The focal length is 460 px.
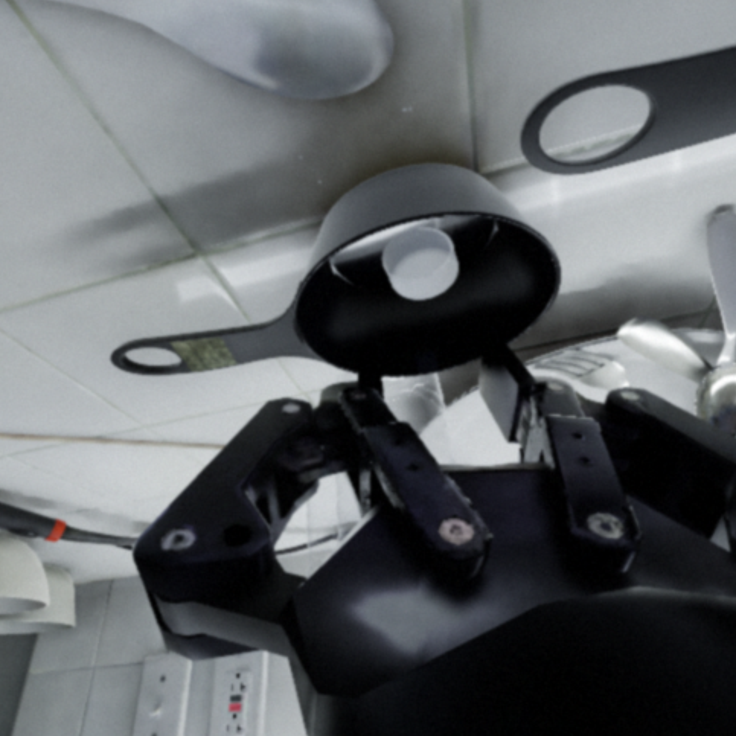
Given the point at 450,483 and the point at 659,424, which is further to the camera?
the point at 659,424

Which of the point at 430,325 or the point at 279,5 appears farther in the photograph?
the point at 430,325

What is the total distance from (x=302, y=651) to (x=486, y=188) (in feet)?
0.465

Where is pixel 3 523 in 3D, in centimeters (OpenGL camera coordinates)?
(-28.9, -12.5, -35.6)

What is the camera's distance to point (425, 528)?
0.244 feet

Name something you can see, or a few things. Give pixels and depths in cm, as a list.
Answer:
- spoon (218, 17): 12.5 cm
- metal fork (614, 374): 24.0 cm
- black round container (517, 259): 18.1 cm
- black measuring cup (684, 90): 10.5 cm
- utensil (672, 354): 22.0 cm

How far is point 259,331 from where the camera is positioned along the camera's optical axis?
0.170 m

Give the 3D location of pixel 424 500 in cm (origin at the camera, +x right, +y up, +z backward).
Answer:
(1.0, -2.4, -8.0)

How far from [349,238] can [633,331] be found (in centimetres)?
14.7

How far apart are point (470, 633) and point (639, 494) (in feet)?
0.266

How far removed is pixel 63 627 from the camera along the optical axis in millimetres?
589

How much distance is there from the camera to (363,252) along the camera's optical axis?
7.51 inches

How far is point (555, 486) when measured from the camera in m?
0.088

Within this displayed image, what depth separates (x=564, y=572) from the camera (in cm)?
7.3

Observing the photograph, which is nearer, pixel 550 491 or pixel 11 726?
pixel 550 491

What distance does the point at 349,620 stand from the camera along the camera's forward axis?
0.066 metres

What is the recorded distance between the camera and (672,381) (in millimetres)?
283
